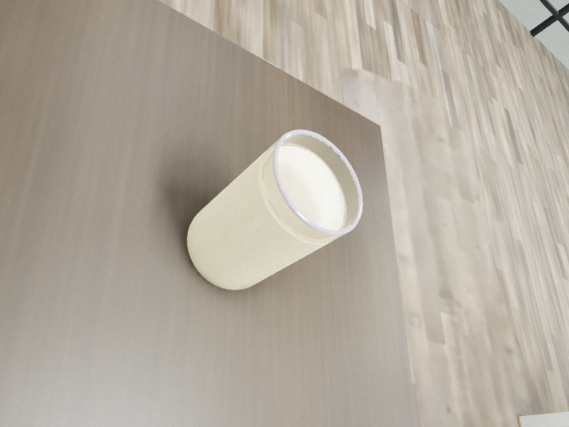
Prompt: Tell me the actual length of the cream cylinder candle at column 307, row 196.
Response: My estimate is 9.4 centimetres.

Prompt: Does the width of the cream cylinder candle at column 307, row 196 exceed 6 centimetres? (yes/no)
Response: No.

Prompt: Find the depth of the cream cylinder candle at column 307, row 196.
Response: I'd say 21.0 centimetres.

